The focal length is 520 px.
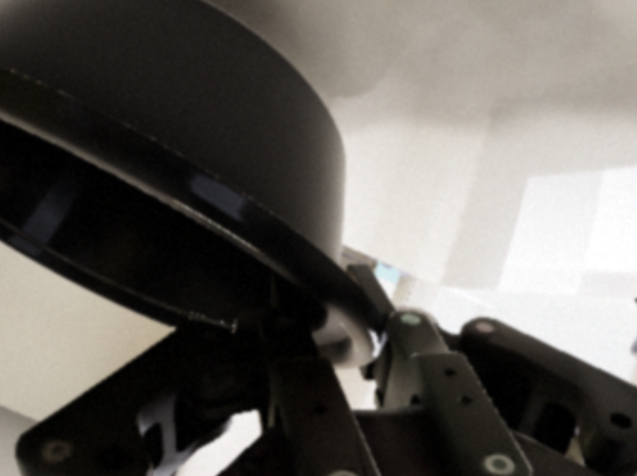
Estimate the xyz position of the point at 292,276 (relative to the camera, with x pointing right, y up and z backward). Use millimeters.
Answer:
(-4, -7, -88)

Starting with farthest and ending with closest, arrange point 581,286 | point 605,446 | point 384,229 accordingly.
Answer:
point 384,229, point 581,286, point 605,446

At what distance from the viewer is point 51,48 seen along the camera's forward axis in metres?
0.085

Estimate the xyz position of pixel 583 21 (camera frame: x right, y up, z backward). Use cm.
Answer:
(4.8, 3.7, -7.9)

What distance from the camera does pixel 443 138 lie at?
150 millimetres

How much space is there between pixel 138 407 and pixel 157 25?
0.075 metres

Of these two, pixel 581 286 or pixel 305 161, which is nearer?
pixel 305 161

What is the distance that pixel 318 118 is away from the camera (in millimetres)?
125

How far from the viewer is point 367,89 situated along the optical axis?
0.453ft

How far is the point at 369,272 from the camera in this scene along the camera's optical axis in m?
0.163

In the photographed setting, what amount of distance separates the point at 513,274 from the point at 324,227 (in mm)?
198

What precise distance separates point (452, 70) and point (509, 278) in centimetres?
21.0

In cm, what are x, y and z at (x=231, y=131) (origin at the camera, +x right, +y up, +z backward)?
(-1.7, 2.1, -9.8)

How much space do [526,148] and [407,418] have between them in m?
0.080

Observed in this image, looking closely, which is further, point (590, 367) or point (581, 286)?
point (581, 286)

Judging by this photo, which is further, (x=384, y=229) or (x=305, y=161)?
(x=384, y=229)

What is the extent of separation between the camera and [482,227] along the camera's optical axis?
0.220 m

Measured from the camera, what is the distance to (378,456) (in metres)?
0.087

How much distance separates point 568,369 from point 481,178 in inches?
3.04

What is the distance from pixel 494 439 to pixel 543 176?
0.301ft

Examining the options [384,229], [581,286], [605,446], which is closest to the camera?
[605,446]

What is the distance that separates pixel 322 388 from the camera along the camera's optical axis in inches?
3.67

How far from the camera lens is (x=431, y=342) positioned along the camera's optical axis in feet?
0.391
